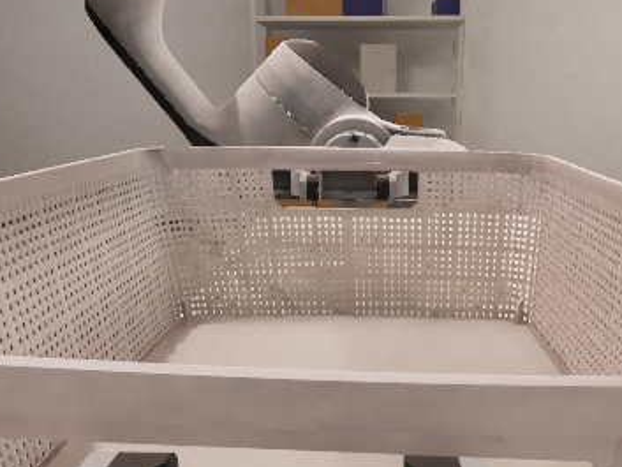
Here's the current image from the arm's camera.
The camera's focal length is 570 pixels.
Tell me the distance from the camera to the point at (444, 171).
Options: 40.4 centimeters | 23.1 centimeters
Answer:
40.4 centimeters
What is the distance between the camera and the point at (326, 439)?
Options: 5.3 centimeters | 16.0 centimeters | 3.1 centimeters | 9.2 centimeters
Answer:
9.2 centimeters
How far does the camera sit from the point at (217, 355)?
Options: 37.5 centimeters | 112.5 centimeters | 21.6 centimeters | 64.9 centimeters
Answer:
37.5 centimeters
